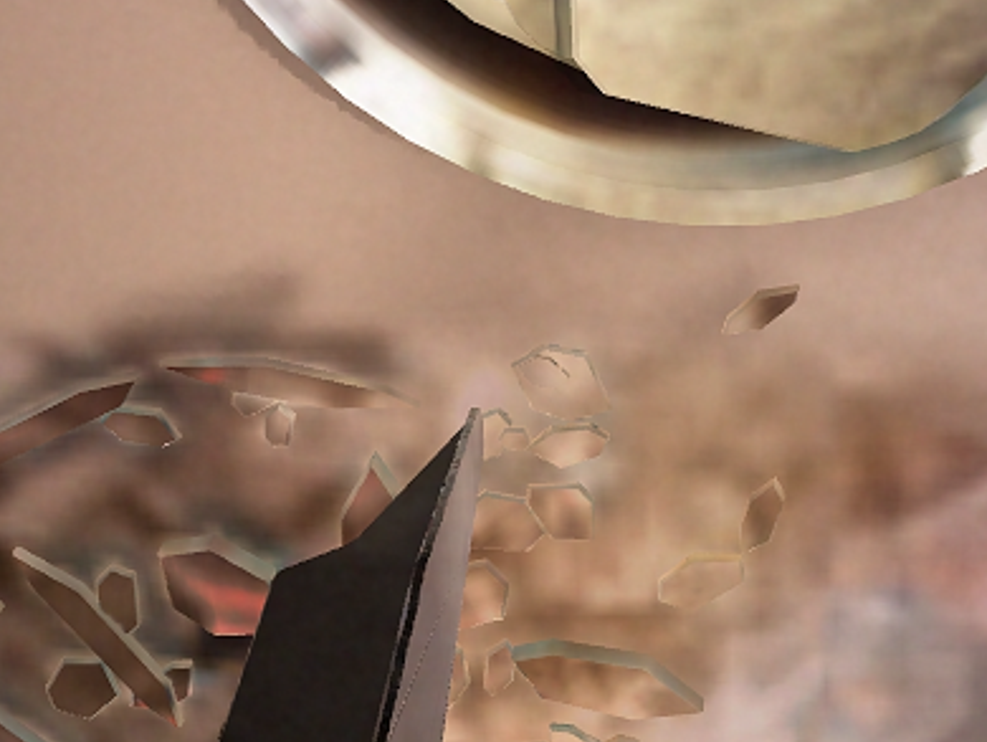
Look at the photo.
Are the gripper fingertips closer than 110 millimeters to the flakes at column 148, row 674? Return JSON. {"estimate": false}
